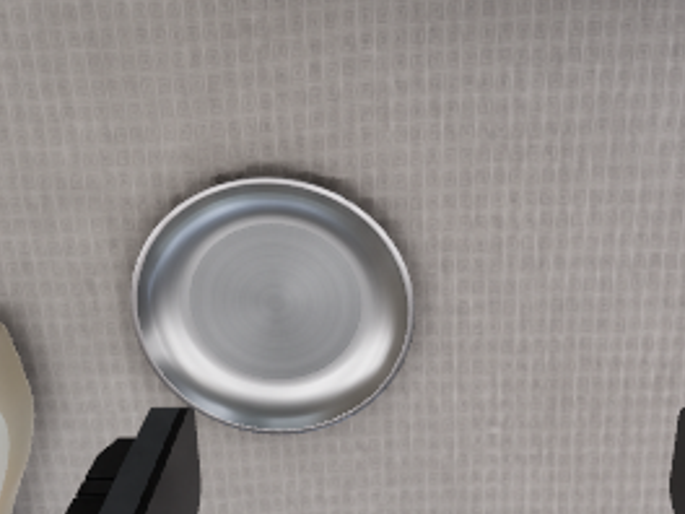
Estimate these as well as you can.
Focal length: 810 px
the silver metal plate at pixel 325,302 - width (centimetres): 14
